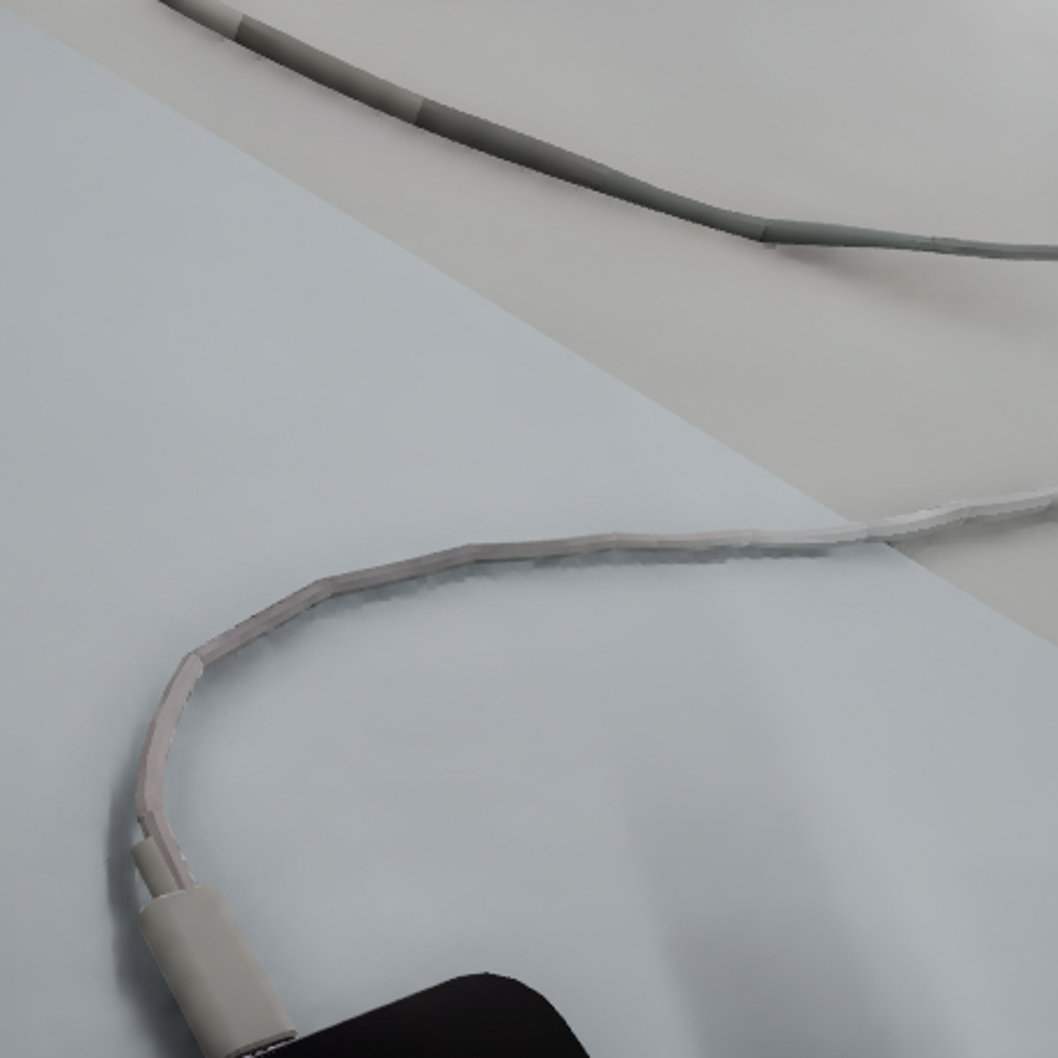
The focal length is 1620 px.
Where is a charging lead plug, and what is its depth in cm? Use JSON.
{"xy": [199, 958], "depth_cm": 18.3}
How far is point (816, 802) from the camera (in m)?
0.260
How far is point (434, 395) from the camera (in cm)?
29.9
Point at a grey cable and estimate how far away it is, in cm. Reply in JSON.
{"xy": [467, 124], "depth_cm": 37.0}
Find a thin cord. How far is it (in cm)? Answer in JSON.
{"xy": [278, 616], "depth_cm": 23.4}
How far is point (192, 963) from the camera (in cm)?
18.2
